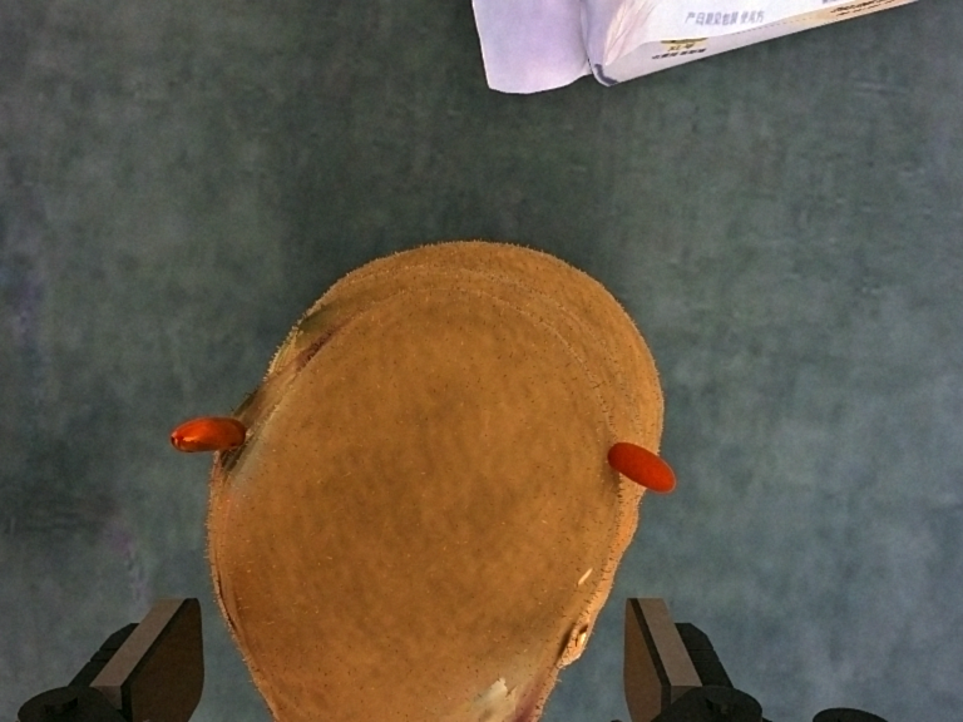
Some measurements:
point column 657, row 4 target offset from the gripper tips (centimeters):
right 7 / up 15 / forward 12
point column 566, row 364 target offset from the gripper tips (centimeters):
right 3 / up 5 / forward 1
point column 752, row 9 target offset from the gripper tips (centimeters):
right 10 / up 15 / forward 12
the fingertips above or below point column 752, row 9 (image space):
below
